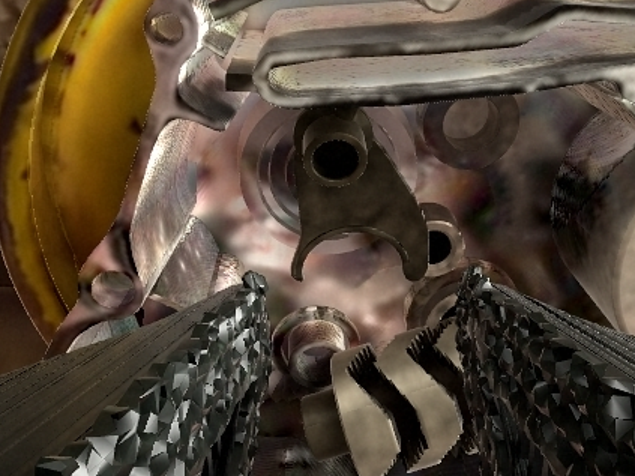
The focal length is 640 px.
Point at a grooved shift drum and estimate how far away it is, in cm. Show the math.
Pixel: (415, 413)
Edges: (371, 345), (409, 472)
Apparent size = sqrt((409 - 371)^2 + (472 - 345)^2) = 133 px
Actual size ≈ 3.6 cm
Depth = focal length * actual size / apparent size = 640 * 3.6 / 133 = 17.3 cm
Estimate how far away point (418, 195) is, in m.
0.196
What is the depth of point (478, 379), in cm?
9.8
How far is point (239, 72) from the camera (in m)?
0.127
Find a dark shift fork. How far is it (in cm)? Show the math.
Pixel: (358, 197)
Edges: (297, 195), (414, 195)
Apparent size = 414 - 297 = 117 px
Actual size ≈ 3.1 cm
Depth = focal length * actual size / apparent size = 640 * 3.1 / 117 = 17.0 cm
